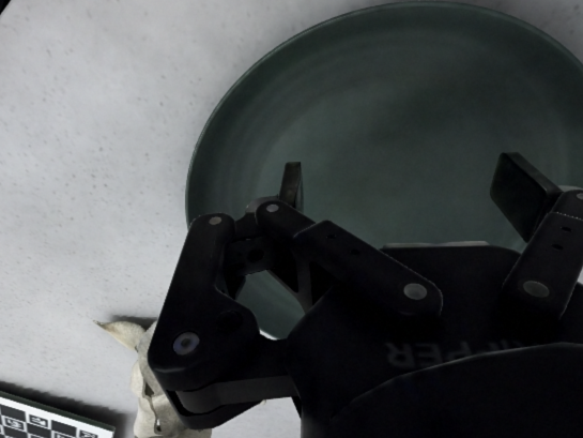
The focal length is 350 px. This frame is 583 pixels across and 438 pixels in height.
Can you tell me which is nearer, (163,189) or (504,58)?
(504,58)

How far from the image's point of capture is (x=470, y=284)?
8.3cm

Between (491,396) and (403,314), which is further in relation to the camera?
(403,314)

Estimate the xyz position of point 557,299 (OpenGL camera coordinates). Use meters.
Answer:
(0.055, -0.017, -0.069)

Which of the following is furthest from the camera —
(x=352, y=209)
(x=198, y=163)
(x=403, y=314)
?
(x=352, y=209)

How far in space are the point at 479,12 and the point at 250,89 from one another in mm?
108

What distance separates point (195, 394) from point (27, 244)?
0.950 feet

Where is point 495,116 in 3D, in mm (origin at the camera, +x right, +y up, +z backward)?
(117, 58, -196)

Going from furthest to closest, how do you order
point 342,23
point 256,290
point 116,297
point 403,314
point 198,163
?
point 116,297
point 256,290
point 198,163
point 342,23
point 403,314

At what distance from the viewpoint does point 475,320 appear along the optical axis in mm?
74

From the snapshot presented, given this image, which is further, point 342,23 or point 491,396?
point 342,23

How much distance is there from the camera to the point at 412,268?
90 mm

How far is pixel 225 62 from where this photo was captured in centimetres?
20.0

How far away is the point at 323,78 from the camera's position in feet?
0.629

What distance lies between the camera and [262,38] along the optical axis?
191 mm

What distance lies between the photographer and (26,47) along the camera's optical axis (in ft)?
0.675

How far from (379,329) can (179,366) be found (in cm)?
4.2

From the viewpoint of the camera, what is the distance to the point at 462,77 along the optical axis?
0.609 feet

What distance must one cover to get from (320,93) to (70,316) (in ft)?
1.027

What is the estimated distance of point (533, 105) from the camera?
185 mm

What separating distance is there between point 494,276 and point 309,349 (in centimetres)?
5.0

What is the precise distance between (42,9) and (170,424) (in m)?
0.314

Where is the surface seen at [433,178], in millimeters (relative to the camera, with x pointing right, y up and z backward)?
(91, 26, -218)
